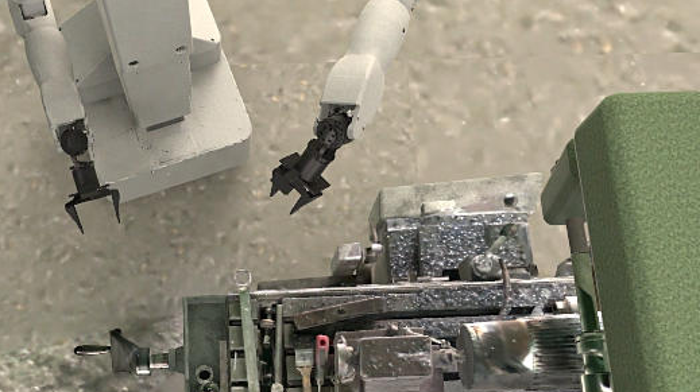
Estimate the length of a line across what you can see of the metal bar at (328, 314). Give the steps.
True span ≈ 18.3 cm
Edge pixels: (294, 322), (382, 302)
Span in the image = √((382 − 294)² + (322 − 302)²) = 90 px
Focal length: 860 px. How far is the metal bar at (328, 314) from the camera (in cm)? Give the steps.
Distance from the camera = focal length × true span / span in the image = 860 × 18.3 / 90 = 174.9 cm
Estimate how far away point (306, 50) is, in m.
3.01
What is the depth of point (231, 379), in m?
1.68
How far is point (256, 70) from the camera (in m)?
2.98
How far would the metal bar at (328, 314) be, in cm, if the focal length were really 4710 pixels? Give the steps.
Distance from the camera = focal length × true span / span in the image = 4710 × 18.3 / 90 = 957.7 cm
